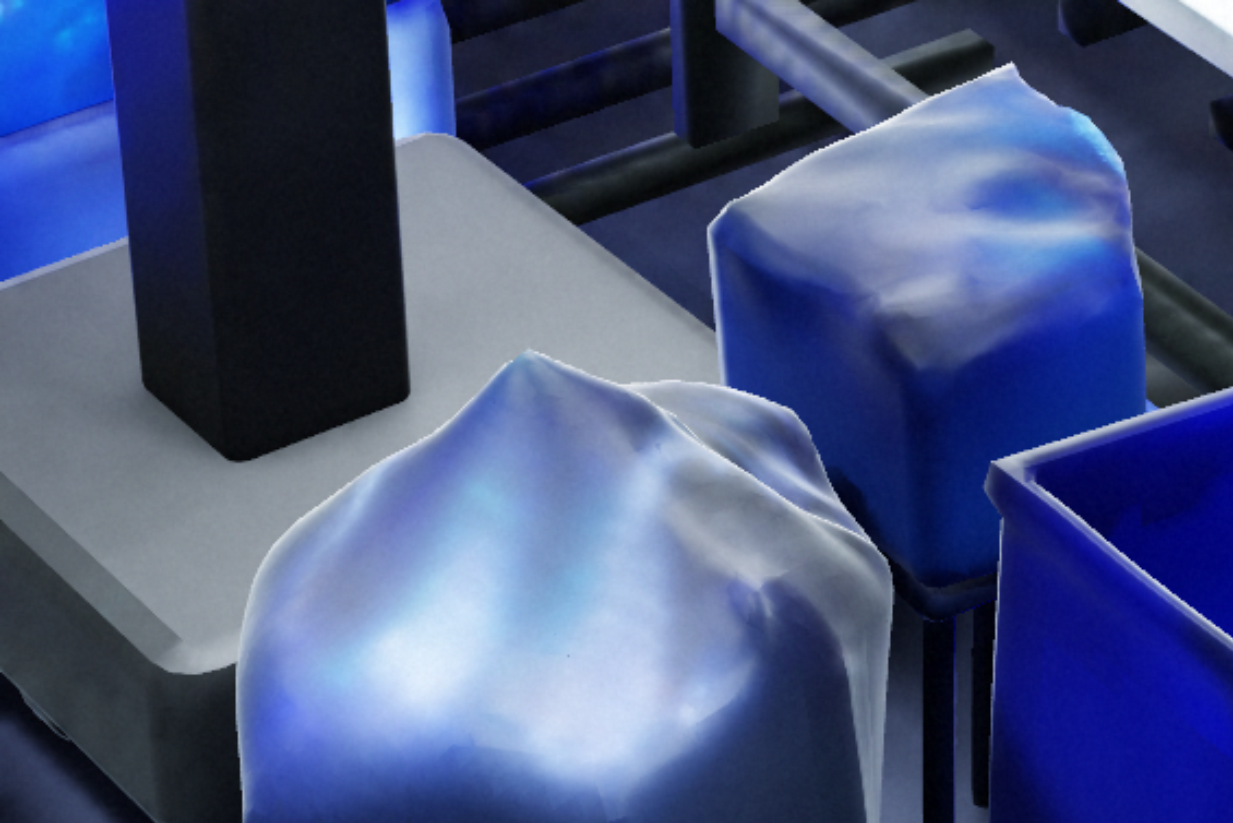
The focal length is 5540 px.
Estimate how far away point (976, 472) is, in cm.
365.7
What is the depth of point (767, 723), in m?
3.337
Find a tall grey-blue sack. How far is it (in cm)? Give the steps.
Position in the image: (688, 693)
Opposite edges: (242, 803), (881, 803)
Apparent size = 881 − 242 = 639 px
True size ≈ 39.5 cm
Distance = focal length × true size / apparent size = 5540 × 39.5 / 639 = 342.5 cm
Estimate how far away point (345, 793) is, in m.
3.340
